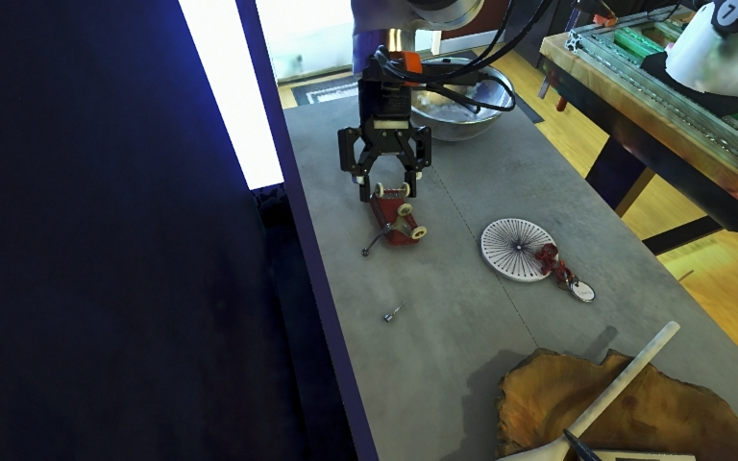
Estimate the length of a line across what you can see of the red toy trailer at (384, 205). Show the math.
Physical size ≈ 9.2 cm
Endpoints: (378, 183), (395, 245)
Size in pixels = √((395 - 378)² + (245 - 183)²) = 64 px
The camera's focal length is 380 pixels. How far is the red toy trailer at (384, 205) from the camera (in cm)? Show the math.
Depth = focal length · physical size / size in pixels = 380 · 9.2 / 64 = 54.6 cm
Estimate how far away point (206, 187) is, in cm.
60.3
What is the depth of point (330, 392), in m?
1.144
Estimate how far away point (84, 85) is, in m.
0.275
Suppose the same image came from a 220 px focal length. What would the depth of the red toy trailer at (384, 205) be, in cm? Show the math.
Depth = focal length · physical size / size in pixels = 220 · 9.2 / 64 = 31.6 cm
